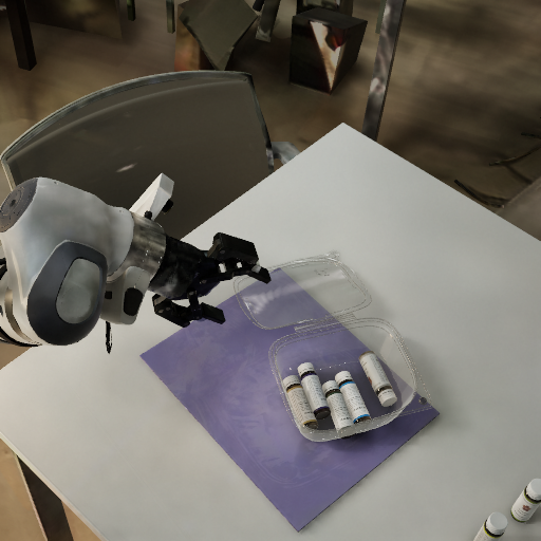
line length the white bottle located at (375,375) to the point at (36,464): 17.8 in
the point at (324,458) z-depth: 41.0 in
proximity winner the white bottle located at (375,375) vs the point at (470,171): the white bottle located at (375,375)
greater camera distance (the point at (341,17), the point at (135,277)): the point at (341,17)
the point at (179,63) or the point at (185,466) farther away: the point at (179,63)
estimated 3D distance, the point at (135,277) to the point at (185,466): 10.2 in
